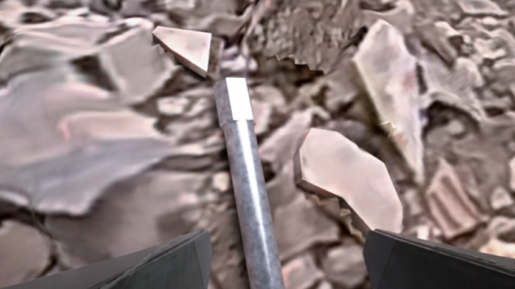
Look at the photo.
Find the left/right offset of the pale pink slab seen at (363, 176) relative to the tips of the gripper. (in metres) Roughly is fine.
right by 0.04 meters

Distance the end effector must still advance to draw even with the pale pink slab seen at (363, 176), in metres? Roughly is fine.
0.06 meters

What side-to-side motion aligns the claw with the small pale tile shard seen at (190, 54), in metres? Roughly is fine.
left by 0.05 meters

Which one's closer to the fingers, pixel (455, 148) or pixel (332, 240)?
pixel (332, 240)

